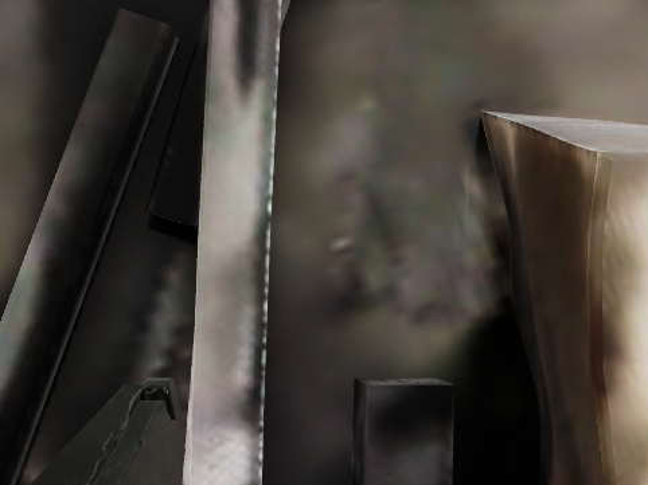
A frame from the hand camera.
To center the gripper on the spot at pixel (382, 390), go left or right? The answer is left.
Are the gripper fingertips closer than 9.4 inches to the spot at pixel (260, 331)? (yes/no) Yes.
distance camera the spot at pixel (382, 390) Its depth is about 11.3 inches.
